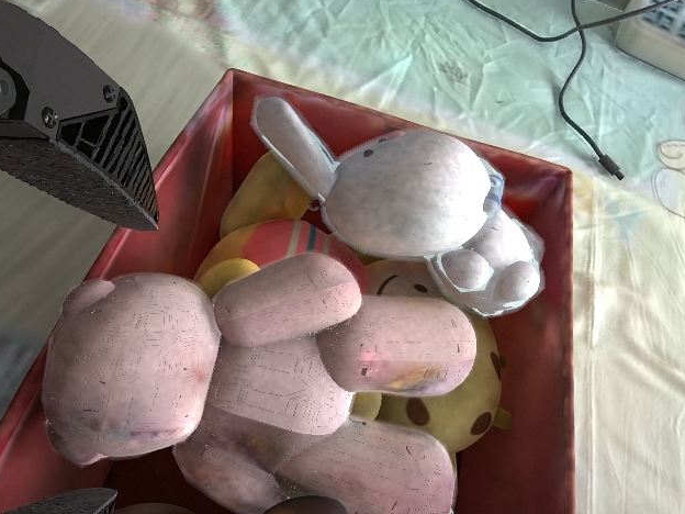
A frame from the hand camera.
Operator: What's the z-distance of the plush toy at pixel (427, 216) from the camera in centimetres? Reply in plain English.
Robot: The distance from the camera to the plush toy at pixel (427, 216) is 21 centimeters.
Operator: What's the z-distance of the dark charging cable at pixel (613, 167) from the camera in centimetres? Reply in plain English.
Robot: The distance from the camera to the dark charging cable at pixel (613, 167) is 45 centimeters.
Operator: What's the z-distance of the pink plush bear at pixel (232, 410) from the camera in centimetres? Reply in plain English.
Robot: The distance from the camera to the pink plush bear at pixel (232, 410) is 18 centimeters.
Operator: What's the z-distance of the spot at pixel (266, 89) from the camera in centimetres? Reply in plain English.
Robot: The distance from the camera to the spot at pixel (266, 89) is 28 centimeters.
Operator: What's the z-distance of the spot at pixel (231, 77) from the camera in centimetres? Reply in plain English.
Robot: The distance from the camera to the spot at pixel (231, 77) is 28 centimeters.
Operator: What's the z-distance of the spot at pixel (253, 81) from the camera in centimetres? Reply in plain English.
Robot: The distance from the camera to the spot at pixel (253, 81) is 28 centimeters.
